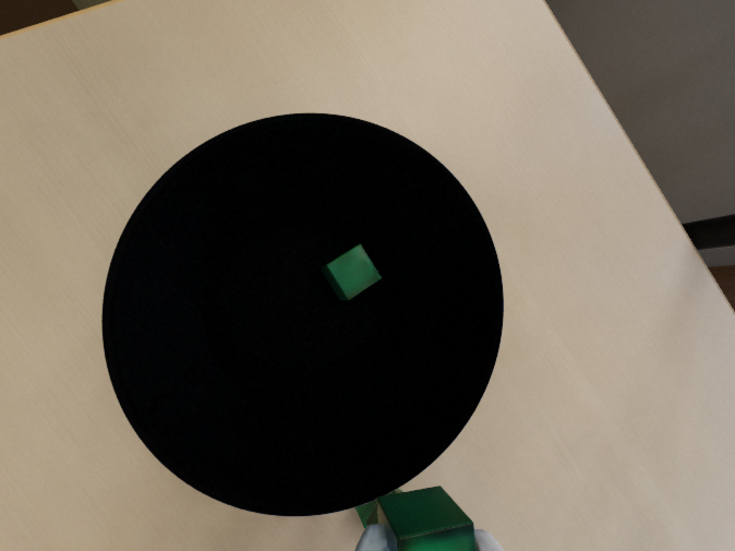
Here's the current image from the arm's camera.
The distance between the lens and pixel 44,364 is 165 mm.
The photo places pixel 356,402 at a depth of 175 mm.
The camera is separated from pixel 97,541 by 167 mm.
